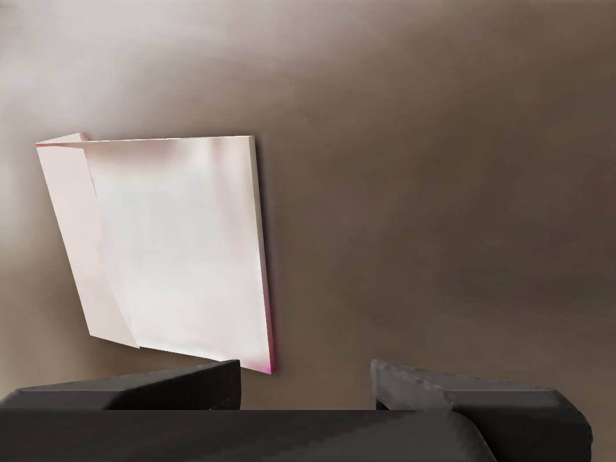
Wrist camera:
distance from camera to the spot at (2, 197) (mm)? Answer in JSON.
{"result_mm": 326}
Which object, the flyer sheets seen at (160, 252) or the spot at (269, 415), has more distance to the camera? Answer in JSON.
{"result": "flyer sheets seen at (160, 252)"}
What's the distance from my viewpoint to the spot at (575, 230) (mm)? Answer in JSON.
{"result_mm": 135}
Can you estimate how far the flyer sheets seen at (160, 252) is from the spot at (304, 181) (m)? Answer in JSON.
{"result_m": 0.103}
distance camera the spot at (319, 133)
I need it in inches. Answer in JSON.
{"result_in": 6.8}
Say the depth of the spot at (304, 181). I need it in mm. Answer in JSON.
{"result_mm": 184}
